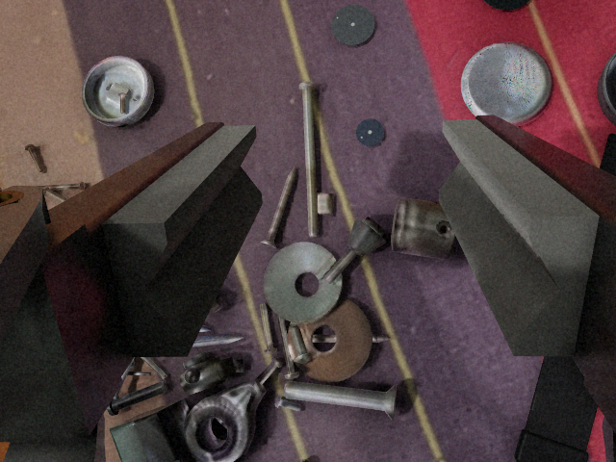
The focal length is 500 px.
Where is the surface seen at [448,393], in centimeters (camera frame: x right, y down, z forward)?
(4.8, 5.5, 16.9)

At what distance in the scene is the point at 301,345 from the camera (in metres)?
0.17

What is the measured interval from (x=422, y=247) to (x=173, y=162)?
0.10 meters

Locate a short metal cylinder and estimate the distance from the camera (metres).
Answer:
[423,217], 0.160 metres

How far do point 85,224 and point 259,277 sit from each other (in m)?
0.13

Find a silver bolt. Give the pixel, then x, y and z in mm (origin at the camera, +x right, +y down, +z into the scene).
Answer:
(386,397), at (26, 55, 163)

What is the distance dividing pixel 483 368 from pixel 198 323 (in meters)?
0.13

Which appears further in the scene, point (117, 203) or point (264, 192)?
point (264, 192)

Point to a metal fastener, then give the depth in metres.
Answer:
(273, 229), 0.181 metres

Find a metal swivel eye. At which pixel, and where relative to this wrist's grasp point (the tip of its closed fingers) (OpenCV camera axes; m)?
(199, 442), offset (-0.045, 0.086, 0.046)

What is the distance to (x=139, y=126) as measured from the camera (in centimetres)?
19.9

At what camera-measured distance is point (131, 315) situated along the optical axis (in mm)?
66

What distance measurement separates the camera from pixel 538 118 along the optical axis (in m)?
0.18

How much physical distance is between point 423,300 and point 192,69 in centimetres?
12.5

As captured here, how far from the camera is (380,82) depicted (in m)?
0.19

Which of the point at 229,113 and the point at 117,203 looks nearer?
the point at 117,203

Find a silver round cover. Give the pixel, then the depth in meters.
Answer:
(512, 96), 0.176 meters

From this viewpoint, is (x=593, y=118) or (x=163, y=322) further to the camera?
(x=593, y=118)

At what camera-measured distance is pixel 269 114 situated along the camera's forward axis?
0.19 metres

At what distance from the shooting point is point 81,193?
7.0 centimetres

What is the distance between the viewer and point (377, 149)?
0.18 metres

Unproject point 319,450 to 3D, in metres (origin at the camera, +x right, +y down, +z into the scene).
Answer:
(0.004, 0.076, 0.173)
